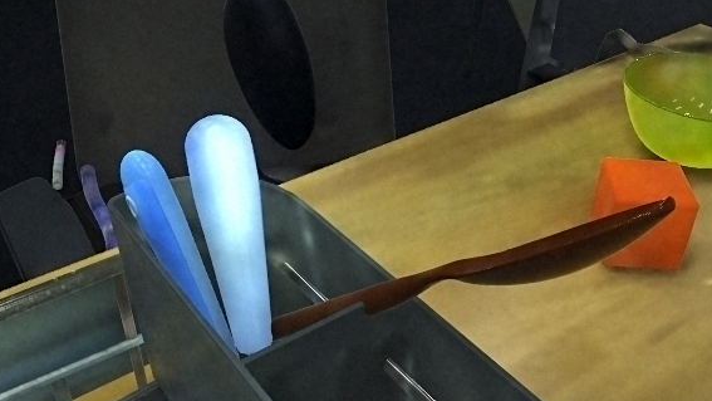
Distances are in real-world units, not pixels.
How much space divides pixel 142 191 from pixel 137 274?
1.31 inches

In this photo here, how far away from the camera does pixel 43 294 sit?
10.86 inches

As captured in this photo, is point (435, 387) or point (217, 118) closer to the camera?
point (435, 387)

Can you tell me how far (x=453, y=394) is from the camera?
0.734 ft

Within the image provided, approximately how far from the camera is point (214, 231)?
0.27m

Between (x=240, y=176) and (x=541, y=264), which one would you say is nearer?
(x=541, y=264)

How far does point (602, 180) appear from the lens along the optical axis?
484 mm

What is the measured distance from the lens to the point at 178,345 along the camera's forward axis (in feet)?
0.82

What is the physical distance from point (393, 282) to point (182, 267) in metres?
0.08

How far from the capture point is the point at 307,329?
217mm

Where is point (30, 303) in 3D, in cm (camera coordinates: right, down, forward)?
(-12.0, 3.8, 27.4)

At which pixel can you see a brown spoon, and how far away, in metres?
(574,253), 0.162 metres

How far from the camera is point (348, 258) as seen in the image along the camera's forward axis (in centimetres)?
25.1

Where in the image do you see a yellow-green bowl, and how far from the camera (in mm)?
(677, 127), 535 mm

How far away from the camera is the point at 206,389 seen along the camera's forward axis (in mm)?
242

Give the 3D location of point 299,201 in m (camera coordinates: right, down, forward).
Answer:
(-0.021, 0.000, 0.269)

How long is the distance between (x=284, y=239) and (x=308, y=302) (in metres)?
0.03

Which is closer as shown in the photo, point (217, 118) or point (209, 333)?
point (209, 333)
